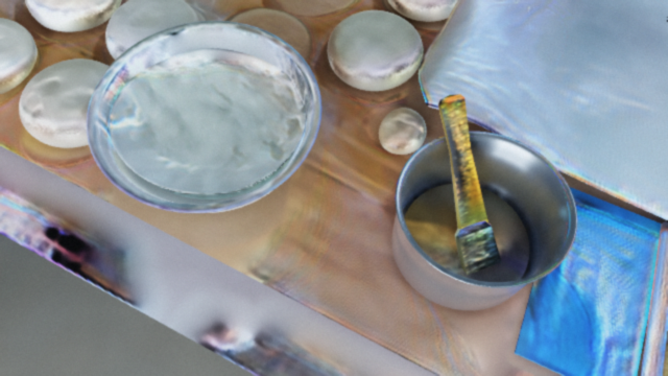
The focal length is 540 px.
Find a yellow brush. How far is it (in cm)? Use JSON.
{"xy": [468, 191], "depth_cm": 44.2}
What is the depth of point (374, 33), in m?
0.562
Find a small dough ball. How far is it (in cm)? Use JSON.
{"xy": [397, 133], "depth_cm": 51.8}
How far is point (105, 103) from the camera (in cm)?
48.4
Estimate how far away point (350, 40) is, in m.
0.559
